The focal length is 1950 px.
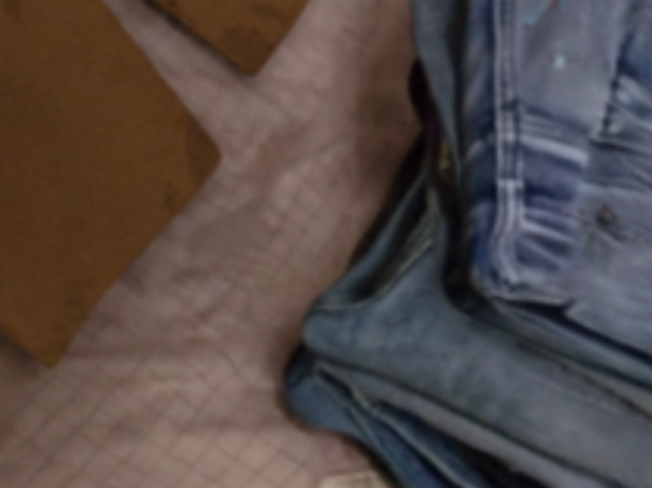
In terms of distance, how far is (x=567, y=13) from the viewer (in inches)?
37.72

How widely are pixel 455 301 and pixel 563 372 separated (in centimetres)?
7.3

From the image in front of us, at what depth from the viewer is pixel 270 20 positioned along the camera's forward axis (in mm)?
1122

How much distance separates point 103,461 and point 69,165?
14.6 cm

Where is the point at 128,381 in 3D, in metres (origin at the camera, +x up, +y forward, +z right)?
(-0.067, 0.967, -0.096)

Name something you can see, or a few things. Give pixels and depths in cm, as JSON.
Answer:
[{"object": "folded blue jeans", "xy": [576, 186], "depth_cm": 92.1}]

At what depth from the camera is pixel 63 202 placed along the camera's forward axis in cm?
95.7

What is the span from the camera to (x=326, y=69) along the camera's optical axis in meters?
1.138

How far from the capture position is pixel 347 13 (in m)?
1.173

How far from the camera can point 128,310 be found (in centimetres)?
97.9

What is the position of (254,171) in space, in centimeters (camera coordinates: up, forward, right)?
(4.0, 106.6, -3.8)

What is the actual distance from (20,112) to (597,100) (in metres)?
0.282

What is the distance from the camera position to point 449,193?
3.098 feet

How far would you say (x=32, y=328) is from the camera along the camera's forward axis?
907 millimetres
